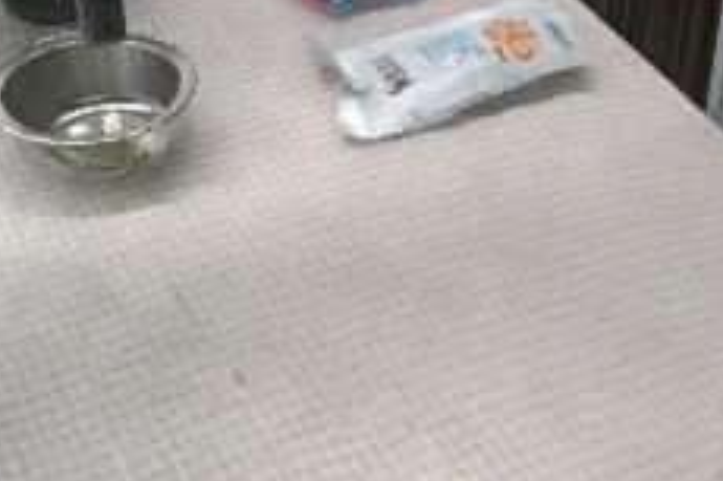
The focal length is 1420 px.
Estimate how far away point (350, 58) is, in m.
0.986
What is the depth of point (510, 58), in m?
0.962
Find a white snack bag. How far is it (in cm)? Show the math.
Position in the image: (413, 70)
Endpoints: (336, 88), (571, 28)
Size in the image = sqrt((571 - 336)**2 + (88 - 28)**2) = 243 px
True size ~ 17.0 cm
Distance = focal length * true size / size in the image = 1420 * 17.0 / 243 = 99.3 cm
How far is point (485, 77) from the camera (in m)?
0.952
